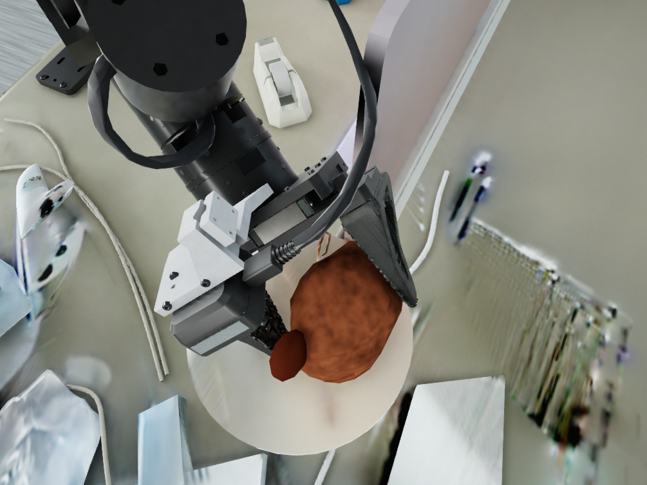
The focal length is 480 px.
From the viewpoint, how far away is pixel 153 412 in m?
0.455

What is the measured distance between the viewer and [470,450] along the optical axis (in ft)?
1.413

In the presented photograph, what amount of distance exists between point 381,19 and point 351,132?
0.365m

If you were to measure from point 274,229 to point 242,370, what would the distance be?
0.138 metres

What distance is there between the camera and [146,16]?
0.580 feet

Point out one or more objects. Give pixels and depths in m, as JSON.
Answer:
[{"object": "charging cord", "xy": [125, 255], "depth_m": 0.561}, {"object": "pale blue charger", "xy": [170, 466], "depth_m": 0.429}, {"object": "white tape dispenser", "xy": [297, 100], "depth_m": 0.618}]

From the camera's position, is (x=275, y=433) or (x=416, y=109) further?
(x=416, y=109)

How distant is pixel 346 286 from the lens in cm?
28.1

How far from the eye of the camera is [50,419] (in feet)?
1.523

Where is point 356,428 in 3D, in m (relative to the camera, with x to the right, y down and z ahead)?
(0.022, 0.125, 0.324)

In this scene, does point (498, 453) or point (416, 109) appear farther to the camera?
point (498, 453)

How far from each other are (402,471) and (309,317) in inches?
9.10

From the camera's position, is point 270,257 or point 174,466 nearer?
point 270,257

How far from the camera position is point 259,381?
34.2cm

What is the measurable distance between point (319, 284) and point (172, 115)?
0.124 meters

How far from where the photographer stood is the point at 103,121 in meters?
0.187

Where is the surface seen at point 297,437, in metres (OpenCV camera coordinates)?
(-0.017, 0.131, 0.323)

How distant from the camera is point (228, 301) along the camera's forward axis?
0.206 m
